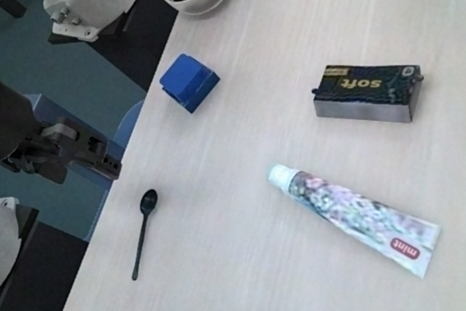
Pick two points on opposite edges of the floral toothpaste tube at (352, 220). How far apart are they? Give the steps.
True span: about 14.9 cm
Edge pixels: (288, 195), (432, 252)
Apparent span = sqrt((432 - 288)^2 + (252 - 195)^2) = 155 px
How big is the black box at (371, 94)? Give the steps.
True span: about 11.4 cm
Edge pixels: (314, 94), (419, 94)
Apparent span = 419 - 314 = 105 px
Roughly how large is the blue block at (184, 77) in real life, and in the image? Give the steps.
True span: about 7.0 cm
Edge pixels: (170, 66), (206, 96)
Apparent span = sqrt((206 - 170)^2 + (96 - 66)^2) = 47 px
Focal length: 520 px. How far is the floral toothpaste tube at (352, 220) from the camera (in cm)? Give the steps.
Distance from the camera = focal length * true span / apparent span = 520 * 14.9 / 155 = 50.0 cm
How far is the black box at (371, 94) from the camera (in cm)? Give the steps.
Distance from the camera = focal length * true span / apparent span = 520 * 11.4 / 105 = 56.5 cm
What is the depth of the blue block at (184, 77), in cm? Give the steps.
Distance from the camera = focal length * true span / apparent span = 520 * 7.0 / 47 = 77.4 cm
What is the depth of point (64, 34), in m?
1.02
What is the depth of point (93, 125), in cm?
204.4
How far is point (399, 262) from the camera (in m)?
0.48
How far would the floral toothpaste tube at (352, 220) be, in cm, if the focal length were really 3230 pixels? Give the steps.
Distance from the camera = focal length * true span / apparent span = 3230 * 14.9 / 155 = 310.5 cm
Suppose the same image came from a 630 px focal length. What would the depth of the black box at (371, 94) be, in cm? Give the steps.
Distance from the camera = focal length * true span / apparent span = 630 * 11.4 / 105 = 68.4 cm
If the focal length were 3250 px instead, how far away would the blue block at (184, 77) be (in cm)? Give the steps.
Distance from the camera = focal length * true span / apparent span = 3250 * 7.0 / 47 = 484.0 cm
